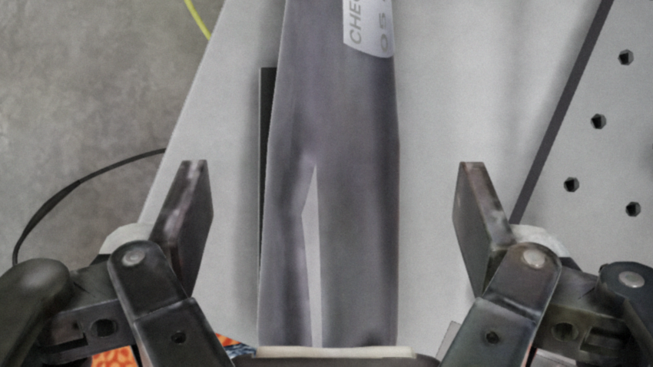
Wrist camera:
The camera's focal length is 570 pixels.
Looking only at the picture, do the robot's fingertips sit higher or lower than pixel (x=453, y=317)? higher
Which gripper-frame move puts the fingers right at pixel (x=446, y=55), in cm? right 4.5 / up 1.4 / forward 6.1
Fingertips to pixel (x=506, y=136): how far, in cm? 8.4
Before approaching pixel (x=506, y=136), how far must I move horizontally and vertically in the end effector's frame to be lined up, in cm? right 6.9 / down 1.4
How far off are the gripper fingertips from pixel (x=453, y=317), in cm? 9.3
